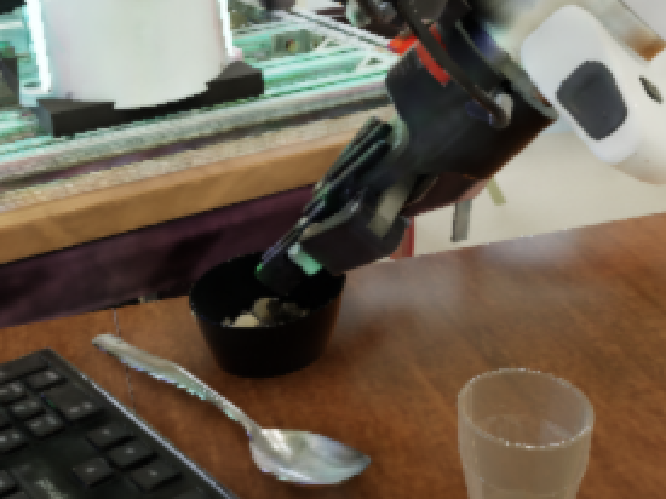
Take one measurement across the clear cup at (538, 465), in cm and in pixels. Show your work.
Physical span ≈ 4.6 cm
Edges: (462, 465), (587, 465)
Apparent span = 587 − 462 = 125 px
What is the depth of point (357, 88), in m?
0.721
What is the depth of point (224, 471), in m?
0.424
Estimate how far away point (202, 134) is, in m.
0.676
